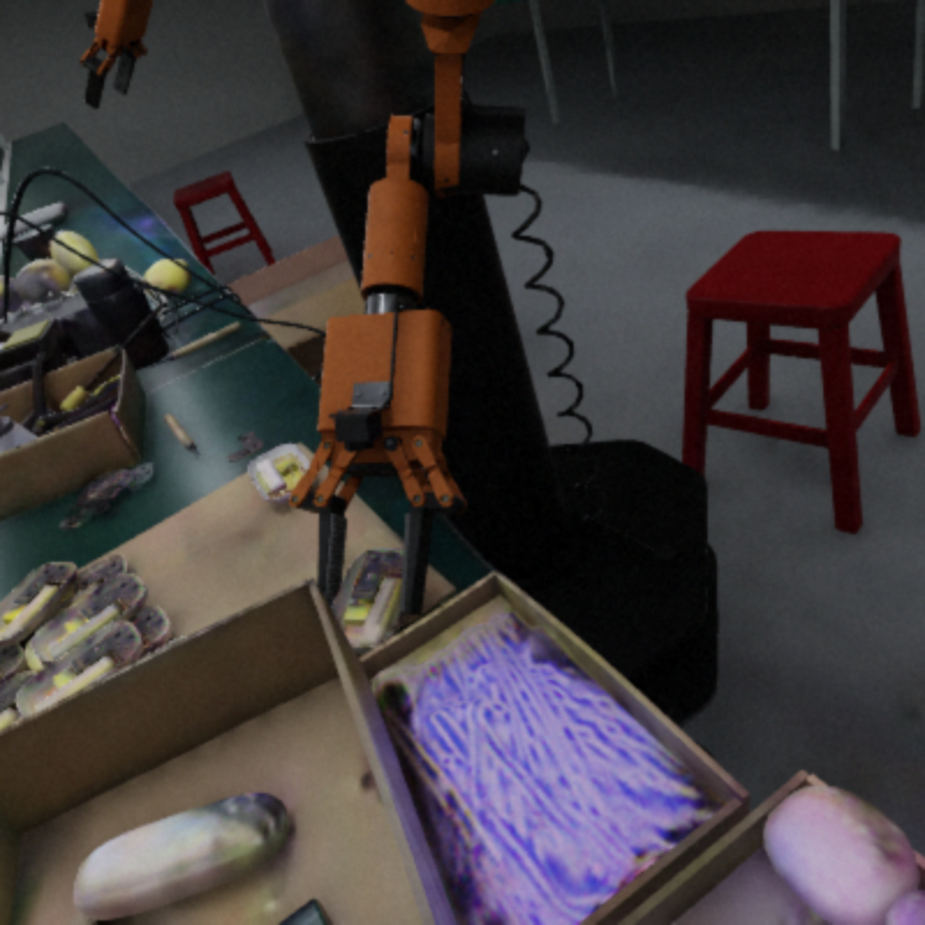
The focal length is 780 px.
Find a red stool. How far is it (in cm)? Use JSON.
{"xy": [863, 262], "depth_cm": 133.2}
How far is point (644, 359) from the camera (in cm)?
214.6
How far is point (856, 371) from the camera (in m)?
1.83
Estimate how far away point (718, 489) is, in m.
1.64
